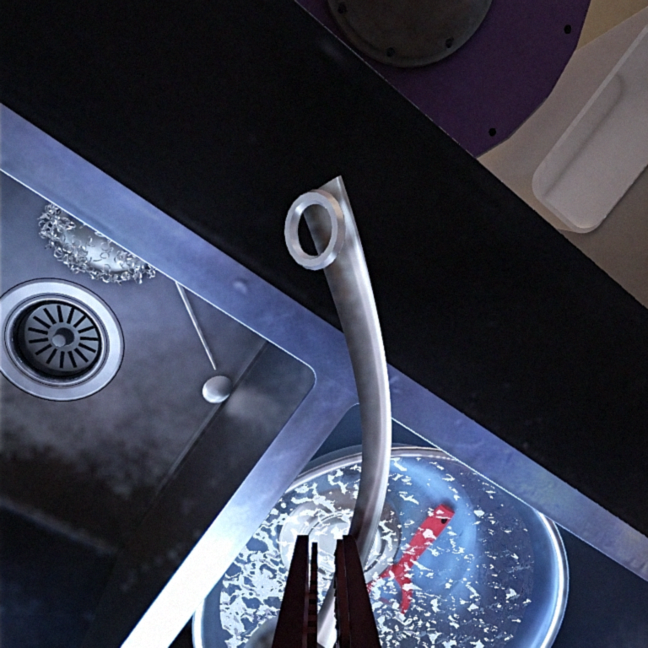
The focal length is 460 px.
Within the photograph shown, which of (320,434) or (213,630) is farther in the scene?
(213,630)

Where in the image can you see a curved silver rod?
(341, 264)

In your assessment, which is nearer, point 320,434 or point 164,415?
point 320,434

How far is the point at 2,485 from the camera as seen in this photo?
0.431 metres

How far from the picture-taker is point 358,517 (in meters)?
0.145

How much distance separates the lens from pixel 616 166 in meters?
0.778

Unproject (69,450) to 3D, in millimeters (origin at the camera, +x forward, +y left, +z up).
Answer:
(430, 239, -119)

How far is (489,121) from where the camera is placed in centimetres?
70.7

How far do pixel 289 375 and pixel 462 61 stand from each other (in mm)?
617

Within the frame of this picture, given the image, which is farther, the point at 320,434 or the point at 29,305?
the point at 29,305

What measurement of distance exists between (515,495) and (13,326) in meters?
0.414

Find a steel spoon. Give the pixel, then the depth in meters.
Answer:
(217, 385), 0.424 meters

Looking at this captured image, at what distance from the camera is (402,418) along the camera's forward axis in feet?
0.820

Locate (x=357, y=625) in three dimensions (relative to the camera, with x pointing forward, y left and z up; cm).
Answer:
(10.8, -0.8, -7.1)

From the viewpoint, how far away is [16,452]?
424mm

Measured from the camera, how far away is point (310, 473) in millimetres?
366

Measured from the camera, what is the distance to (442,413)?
0.252m

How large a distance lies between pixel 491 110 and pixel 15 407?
28.72 inches

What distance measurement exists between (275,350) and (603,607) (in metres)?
0.419

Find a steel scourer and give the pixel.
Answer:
(74,231)
